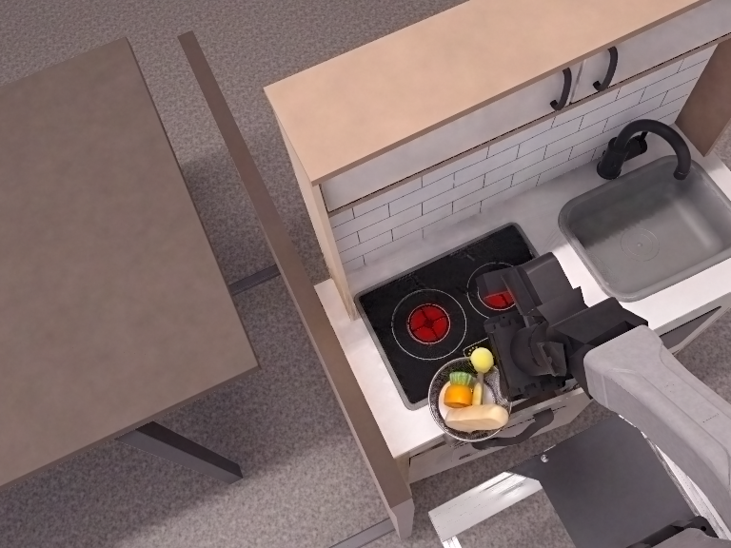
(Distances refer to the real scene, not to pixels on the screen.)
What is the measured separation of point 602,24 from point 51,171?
0.921 metres

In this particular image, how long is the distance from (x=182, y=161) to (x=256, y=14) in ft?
1.968

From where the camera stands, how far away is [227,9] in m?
2.166

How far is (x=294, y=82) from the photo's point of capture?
1.913 feet

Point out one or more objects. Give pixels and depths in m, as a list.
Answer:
- wire mesh basket (441, 412): 0.875 m

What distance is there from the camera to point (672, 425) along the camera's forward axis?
471mm

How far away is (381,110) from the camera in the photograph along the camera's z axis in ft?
1.842

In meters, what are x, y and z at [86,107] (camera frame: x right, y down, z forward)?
(-0.504, -0.301, 1.159)

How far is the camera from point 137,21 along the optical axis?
7.161ft

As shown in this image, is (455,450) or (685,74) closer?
(685,74)

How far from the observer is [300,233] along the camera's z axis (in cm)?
179.1

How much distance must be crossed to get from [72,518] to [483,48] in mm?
1472

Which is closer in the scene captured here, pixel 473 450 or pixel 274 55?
pixel 473 450

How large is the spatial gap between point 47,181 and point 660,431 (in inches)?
40.13

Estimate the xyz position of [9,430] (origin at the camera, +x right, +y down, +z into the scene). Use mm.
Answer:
(-512, 225, 924)

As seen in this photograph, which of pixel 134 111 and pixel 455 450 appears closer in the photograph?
pixel 455 450

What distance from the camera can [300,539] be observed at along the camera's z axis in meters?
1.466

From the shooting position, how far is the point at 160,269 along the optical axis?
1.009 meters
